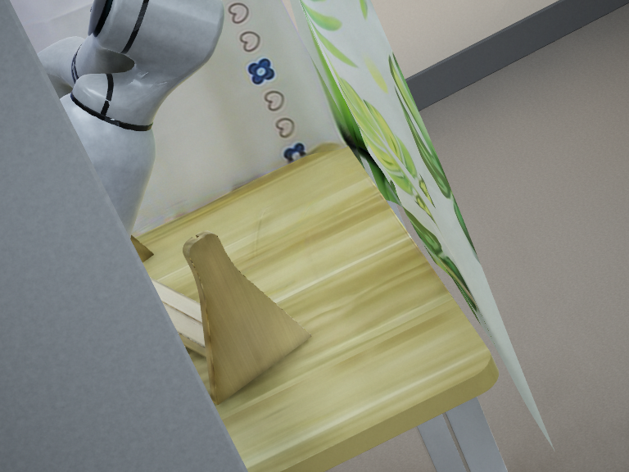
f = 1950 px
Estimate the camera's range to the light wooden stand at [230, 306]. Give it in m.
2.15 metres

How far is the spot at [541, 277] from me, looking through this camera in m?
3.46 metres

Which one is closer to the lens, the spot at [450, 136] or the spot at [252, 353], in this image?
the spot at [252, 353]

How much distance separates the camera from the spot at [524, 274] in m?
3.49 metres

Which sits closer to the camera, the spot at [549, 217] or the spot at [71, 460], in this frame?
the spot at [71, 460]

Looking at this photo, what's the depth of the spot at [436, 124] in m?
4.03 metres

